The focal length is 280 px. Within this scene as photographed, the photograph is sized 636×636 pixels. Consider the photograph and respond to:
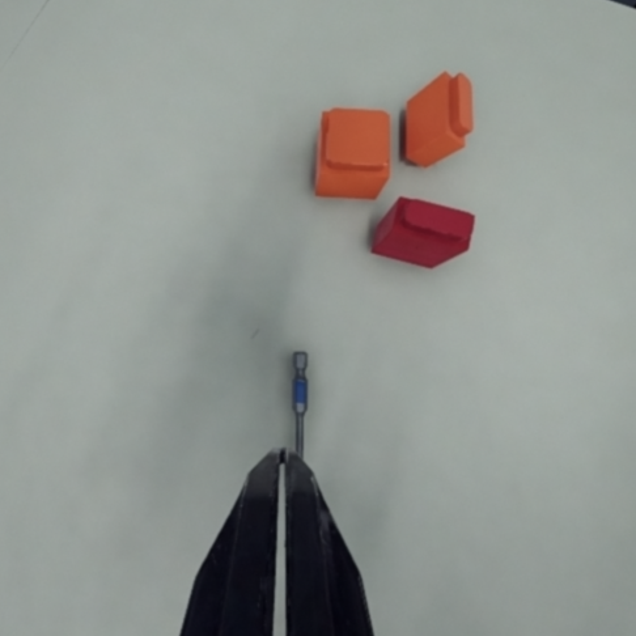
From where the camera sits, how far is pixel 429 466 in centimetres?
13.7

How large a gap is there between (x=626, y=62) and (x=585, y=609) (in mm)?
274

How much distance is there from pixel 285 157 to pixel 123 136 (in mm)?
87

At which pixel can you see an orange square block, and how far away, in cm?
[340,140], 11.7 cm

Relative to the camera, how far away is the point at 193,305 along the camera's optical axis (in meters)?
0.128

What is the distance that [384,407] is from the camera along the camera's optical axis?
13.7 centimetres

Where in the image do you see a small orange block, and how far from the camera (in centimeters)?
(444, 98), 12.5 centimeters

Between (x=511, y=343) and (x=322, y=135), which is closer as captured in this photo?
(x=322, y=135)

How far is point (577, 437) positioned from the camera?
0.484 ft

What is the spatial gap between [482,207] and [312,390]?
0.416 feet

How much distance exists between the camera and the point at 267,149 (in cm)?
13.9

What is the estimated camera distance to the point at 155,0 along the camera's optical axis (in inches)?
5.40

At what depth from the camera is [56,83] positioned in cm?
12.7

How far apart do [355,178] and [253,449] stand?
0.131 metres

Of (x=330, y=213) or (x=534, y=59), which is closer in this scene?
(x=330, y=213)

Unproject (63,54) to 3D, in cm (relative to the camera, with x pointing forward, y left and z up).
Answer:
(12.8, 14.2, 14.6)

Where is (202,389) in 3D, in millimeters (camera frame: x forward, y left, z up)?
(126, 56, -32)

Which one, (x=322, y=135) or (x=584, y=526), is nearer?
(x=322, y=135)

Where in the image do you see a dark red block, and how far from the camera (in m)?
(415,229), 0.113 m

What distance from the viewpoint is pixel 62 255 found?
121 millimetres
